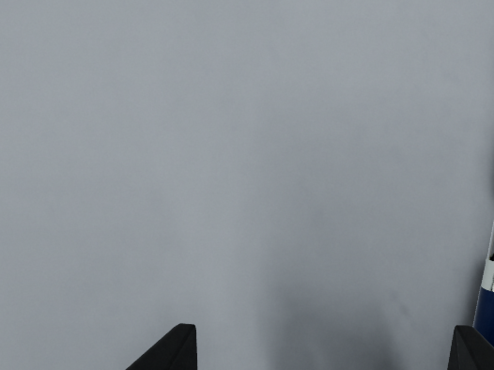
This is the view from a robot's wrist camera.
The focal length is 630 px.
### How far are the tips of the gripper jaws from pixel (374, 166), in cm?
4.4 cm.

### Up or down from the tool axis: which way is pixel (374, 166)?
Up.

